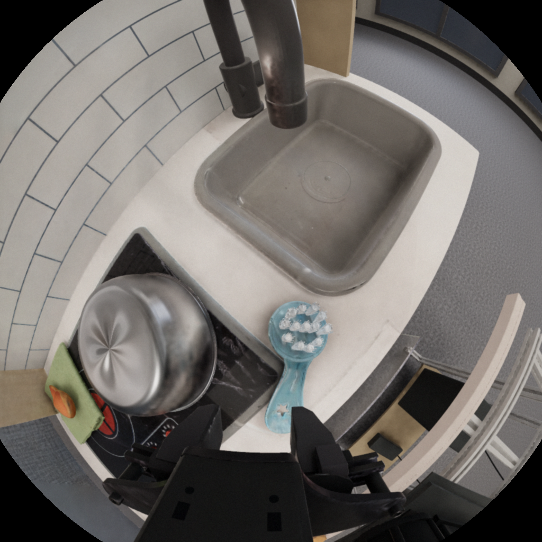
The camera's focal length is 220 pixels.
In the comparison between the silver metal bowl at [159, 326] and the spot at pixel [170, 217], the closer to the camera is the silver metal bowl at [159, 326].
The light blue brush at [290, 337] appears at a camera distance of 12.2 centimeters.
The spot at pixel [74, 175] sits 12.3 centimeters from the camera.
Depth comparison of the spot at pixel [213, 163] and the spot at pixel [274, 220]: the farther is the spot at pixel [274, 220].
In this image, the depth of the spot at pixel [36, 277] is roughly 13.3 centimeters.
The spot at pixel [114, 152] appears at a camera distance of 14.4 centimeters.
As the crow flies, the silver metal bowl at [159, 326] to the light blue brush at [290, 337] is 7.6 centimeters.
